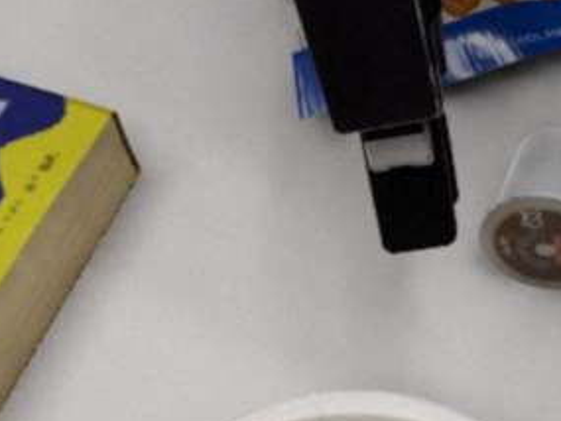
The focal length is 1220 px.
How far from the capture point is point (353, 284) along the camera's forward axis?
471 millimetres

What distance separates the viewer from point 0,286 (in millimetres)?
436

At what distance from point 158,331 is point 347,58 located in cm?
20.5

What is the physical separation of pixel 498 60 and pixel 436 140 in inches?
6.89

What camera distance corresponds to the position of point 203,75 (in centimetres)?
53.8

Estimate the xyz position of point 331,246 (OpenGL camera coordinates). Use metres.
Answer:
(0.020, -0.014, -0.481)

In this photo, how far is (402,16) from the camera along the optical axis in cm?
28.4

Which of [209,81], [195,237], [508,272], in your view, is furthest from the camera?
[209,81]

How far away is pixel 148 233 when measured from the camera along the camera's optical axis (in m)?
0.496

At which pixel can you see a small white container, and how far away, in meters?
[556, 201], 0.422 meters

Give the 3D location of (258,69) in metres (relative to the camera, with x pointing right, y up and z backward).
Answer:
(-0.009, 0.060, -0.537)

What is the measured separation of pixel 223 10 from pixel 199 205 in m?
0.105

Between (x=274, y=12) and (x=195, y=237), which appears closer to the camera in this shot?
(x=195, y=237)

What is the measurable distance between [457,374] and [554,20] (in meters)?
0.157

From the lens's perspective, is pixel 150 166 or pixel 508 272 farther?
pixel 150 166

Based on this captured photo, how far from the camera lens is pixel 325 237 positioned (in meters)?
0.484

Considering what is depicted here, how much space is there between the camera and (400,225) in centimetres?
34.2

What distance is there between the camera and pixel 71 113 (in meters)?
0.479
